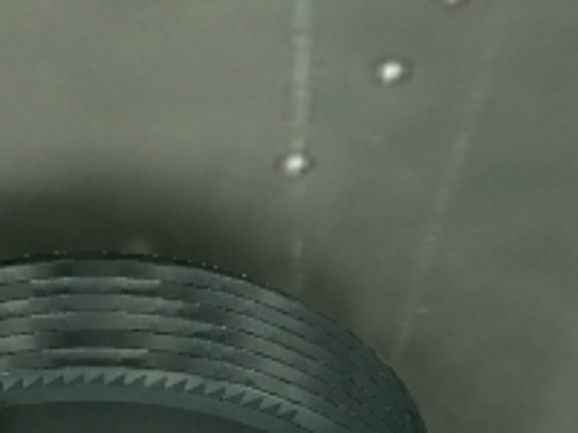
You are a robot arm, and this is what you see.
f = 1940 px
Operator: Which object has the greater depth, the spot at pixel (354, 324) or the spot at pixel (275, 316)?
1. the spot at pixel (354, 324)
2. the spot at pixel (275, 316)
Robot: 1
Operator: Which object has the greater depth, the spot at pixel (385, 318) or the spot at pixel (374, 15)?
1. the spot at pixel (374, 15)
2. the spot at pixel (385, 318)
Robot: 2
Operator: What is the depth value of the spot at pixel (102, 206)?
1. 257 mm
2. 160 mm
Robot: 2
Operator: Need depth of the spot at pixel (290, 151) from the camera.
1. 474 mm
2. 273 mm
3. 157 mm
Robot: 3
